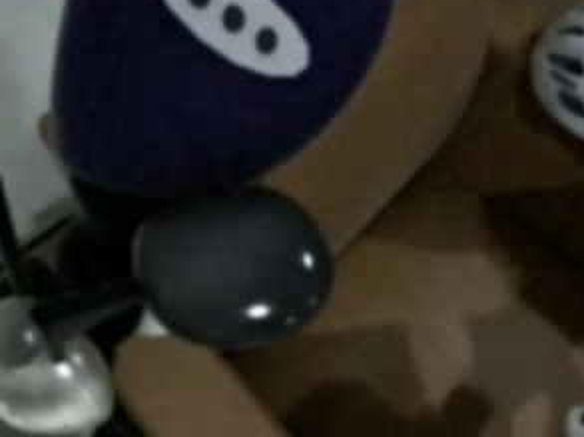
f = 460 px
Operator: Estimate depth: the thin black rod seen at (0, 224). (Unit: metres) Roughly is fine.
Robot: 0.17
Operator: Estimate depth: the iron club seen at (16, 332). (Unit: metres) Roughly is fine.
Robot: 0.23
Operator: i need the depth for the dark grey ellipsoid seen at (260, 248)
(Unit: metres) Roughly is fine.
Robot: 0.18
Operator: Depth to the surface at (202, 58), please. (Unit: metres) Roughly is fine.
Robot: 0.17
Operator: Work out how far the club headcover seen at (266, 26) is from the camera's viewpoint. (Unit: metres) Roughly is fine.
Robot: 0.17
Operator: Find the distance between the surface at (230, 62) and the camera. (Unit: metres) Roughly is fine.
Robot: 0.17
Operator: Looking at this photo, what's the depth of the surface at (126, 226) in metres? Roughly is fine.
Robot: 0.23
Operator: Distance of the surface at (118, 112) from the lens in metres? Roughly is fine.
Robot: 0.17
